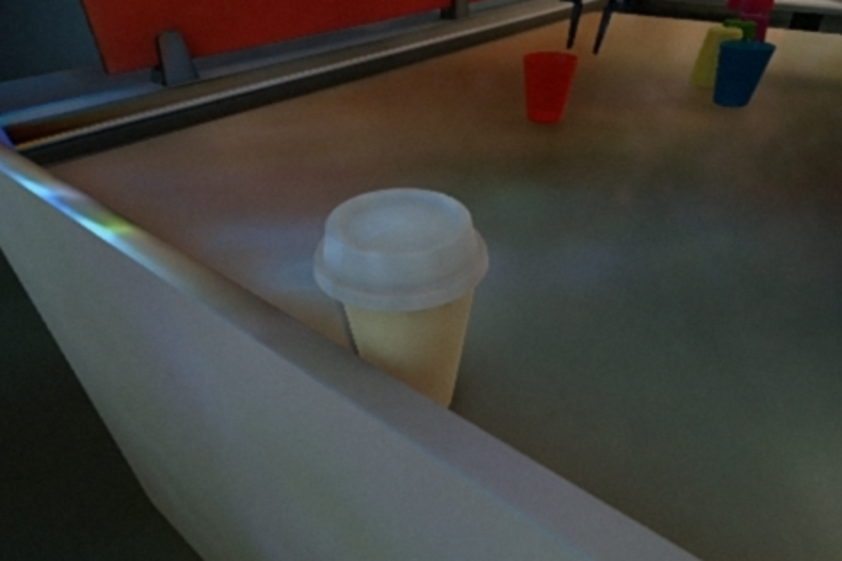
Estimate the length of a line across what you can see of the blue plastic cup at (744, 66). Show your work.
Real span ≈ 10.9 cm
Edges: (739, 108), (748, 39)
Span in the image = sqrt((748 - 739)^2 + (108 - 39)^2) = 70 px
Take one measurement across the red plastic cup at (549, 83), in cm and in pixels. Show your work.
Real span ≈ 10.9 cm
Edges: (549, 51), (549, 123)
Span in the image = 123 - 51 = 72 px
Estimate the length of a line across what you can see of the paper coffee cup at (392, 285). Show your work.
Real span ≈ 8.7 cm
Edges: (313, 264), (470, 307)
Span in the image = sqrt((470 - 313)^2 + (307 - 264)^2) = 163 px
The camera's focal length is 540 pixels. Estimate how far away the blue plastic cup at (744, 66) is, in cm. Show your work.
Depth = focal length * real span / span in the image = 540 * 10.9 / 70 = 84.1 cm
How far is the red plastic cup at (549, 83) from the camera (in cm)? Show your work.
Depth = focal length * real span / span in the image = 540 * 10.9 / 72 = 81.8 cm
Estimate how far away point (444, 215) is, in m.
0.295
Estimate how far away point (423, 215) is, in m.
0.295
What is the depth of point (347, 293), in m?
0.265
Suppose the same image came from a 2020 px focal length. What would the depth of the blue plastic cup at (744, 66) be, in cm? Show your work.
Depth = focal length * real span / span in the image = 2020 * 10.9 / 70 = 314.5 cm
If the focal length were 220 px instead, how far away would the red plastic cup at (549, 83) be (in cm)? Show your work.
Depth = focal length * real span / span in the image = 220 * 10.9 / 72 = 33.3 cm
